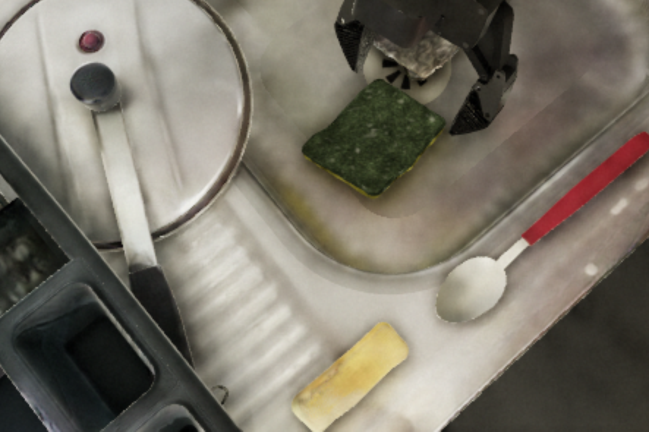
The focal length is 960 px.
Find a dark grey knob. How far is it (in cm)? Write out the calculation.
Pixel: (103, 79)
Endpoints: (77, 67), (114, 105)
Apparent size = sqrt((114 - 77)**2 + (105 - 67)**2) = 53 px
Physical size ~ 3.6 cm
Distance = focal length * physical size / apparent size = 960 * 3.6 / 53 = 65.2 cm
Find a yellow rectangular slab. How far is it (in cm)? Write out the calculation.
Pixel: (353, 363)
Endpoints: (301, 420), (399, 335)
Apparent size = sqrt((399 - 301)**2 + (420 - 335)**2) = 130 px
Physical size ~ 8.3 cm
Distance = focal length * physical size / apparent size = 960 * 8.3 / 130 = 61.3 cm
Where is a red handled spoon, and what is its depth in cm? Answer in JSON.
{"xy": [479, 281], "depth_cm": 66.8}
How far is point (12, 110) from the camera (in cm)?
68.0
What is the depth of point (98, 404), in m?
0.600
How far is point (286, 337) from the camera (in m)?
0.652
